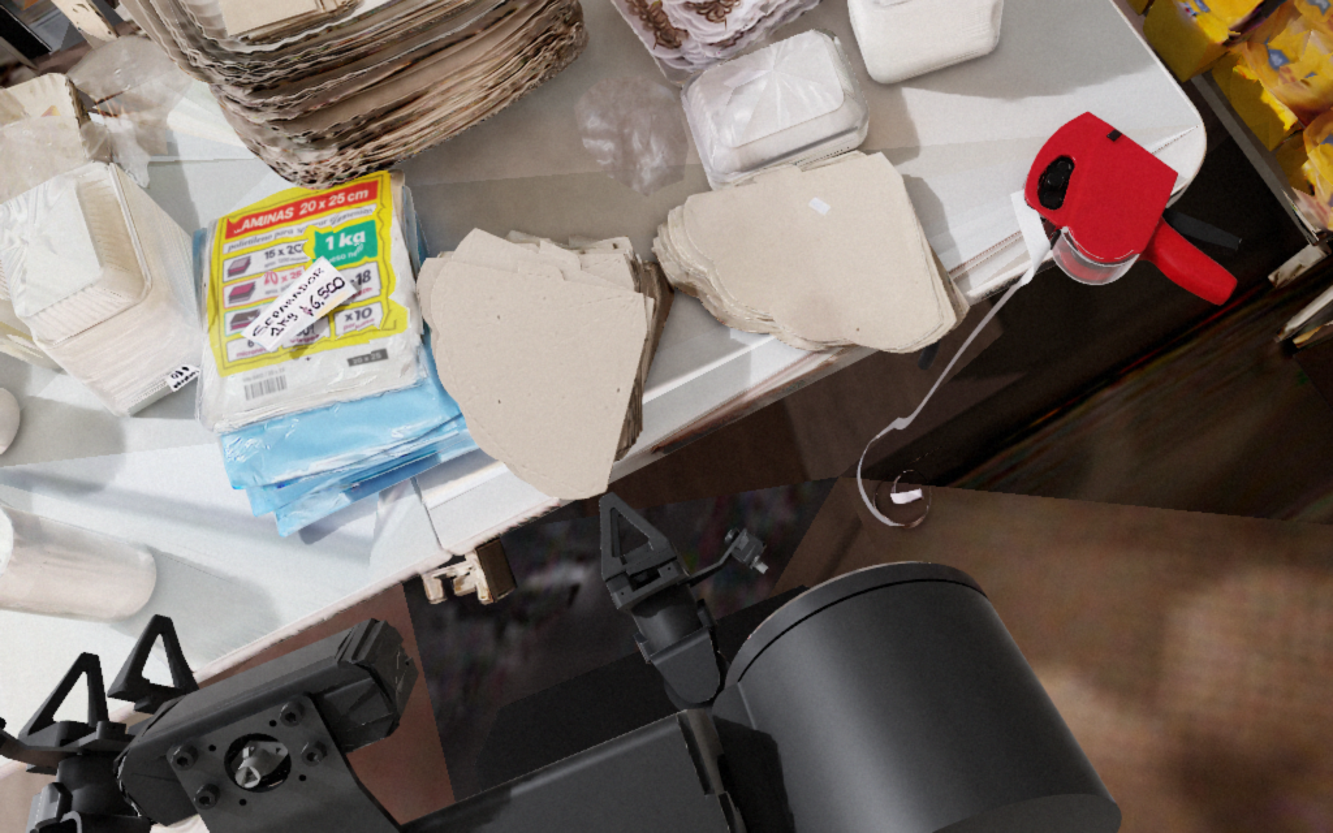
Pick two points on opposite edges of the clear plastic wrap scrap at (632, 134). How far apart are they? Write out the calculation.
True span ≈ 11.1 cm
Edges: (588, 149), (680, 119)
Span in the image = √((680 − 588)² + (149 − 119)²) = 97 px
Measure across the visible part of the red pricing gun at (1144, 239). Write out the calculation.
True span ≈ 23.2 cm
Edges: (1034, 160), (1227, 299)
Span in the image = √((1227 − 1034)² + (299 − 160)²) = 238 px
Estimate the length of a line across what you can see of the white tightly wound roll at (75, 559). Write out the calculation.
True span ≈ 9.4 cm
Edges: (67, 619), (80, 526)
Span in the image = √((80 − 67)² + (619 − 526)²) = 94 px
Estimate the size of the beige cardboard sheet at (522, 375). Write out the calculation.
True span ≈ 20.6 cm
Edges: (501, 461), (551, 265)
Span in the image = √((551 − 501)² + (461 − 265)²) = 202 px
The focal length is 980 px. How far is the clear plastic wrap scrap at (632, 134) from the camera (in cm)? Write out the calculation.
Distance = focal length × true span ÷ span in the image = 980 × 11.1 ÷ 97 = 112.1 cm
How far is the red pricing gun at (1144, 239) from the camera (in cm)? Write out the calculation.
Distance = focal length × true span ÷ span in the image = 980 × 23.2 ÷ 238 = 95.5 cm
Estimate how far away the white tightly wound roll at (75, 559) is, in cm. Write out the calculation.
Distance = focal length × true span ÷ span in the image = 980 × 9.4 ÷ 94 = 98.0 cm
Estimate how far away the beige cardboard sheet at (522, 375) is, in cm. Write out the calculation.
Distance = focal length × true span ÷ span in the image = 980 × 20.6 ÷ 202 = 99.9 cm
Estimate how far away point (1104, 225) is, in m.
0.978
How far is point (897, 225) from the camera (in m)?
1.008
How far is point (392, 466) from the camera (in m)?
1.008
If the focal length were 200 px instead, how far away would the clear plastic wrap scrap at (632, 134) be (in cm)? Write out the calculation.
Distance = focal length × true span ÷ span in the image = 200 × 11.1 ÷ 97 = 22.9 cm
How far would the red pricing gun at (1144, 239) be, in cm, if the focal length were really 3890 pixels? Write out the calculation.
Distance = focal length × true span ÷ span in the image = 3890 × 23.2 ÷ 238 = 379.2 cm
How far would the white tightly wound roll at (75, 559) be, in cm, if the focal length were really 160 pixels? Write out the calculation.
Distance = focal length × true span ÷ span in the image = 160 × 9.4 ÷ 94 = 16.0 cm
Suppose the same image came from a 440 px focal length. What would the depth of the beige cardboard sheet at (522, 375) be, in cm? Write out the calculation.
Distance = focal length × true span ÷ span in the image = 440 × 20.6 ÷ 202 = 44.9 cm
